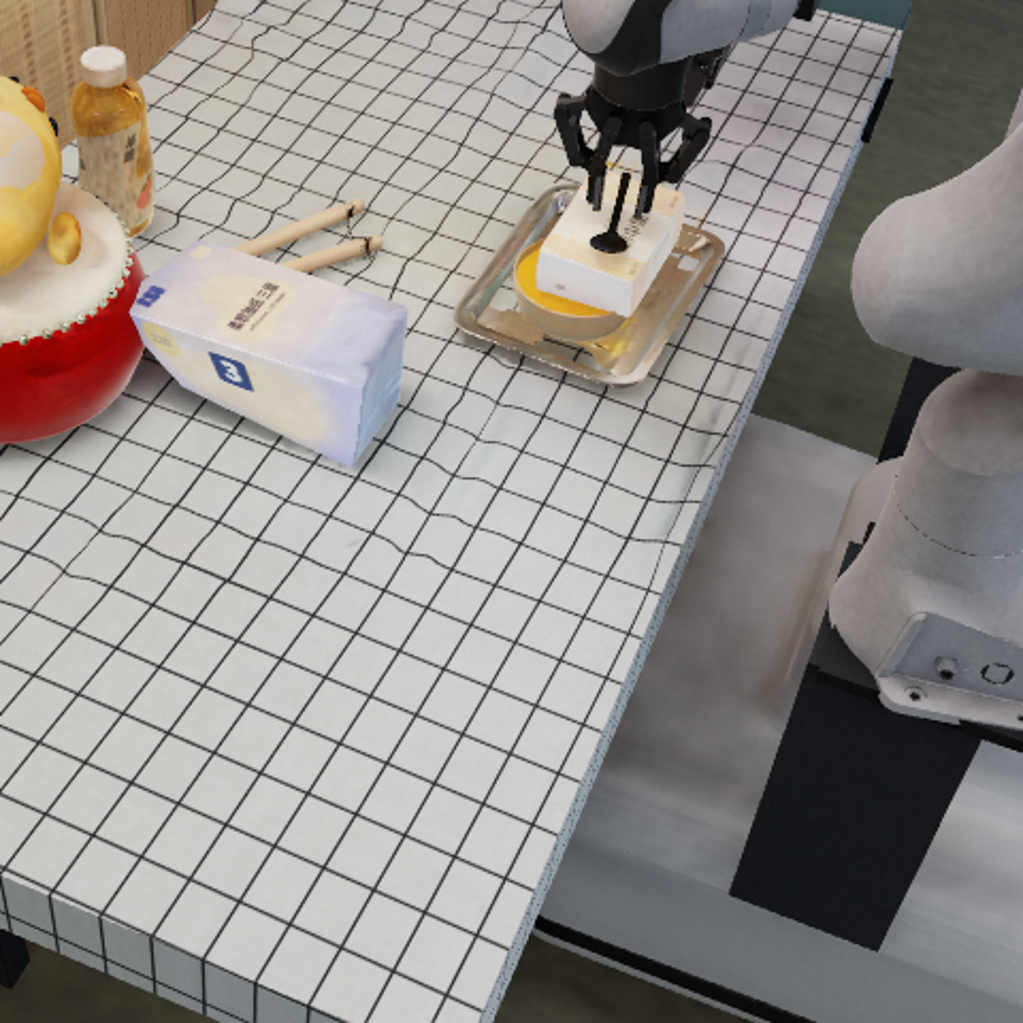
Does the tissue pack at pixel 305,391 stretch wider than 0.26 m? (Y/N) N
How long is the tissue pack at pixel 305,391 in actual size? approx. 0.24 m
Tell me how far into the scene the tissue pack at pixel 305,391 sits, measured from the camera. approx. 1.39 m
